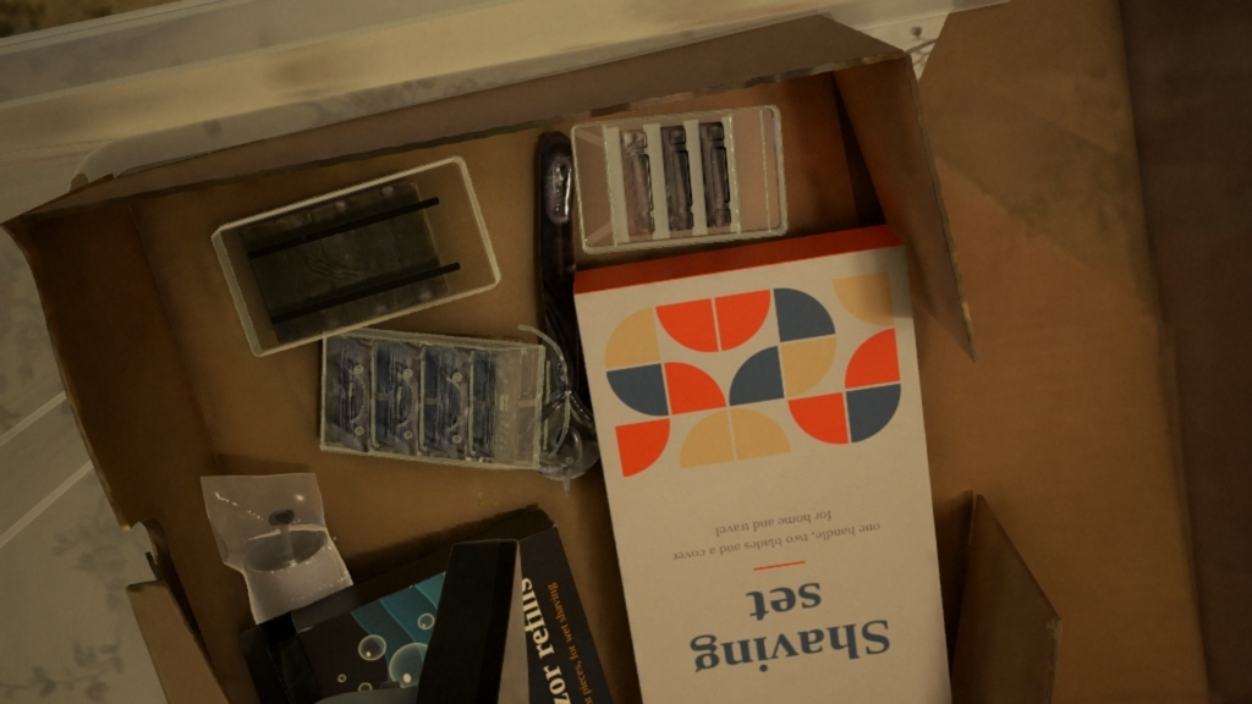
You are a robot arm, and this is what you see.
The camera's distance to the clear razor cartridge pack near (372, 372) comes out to 20 inches.
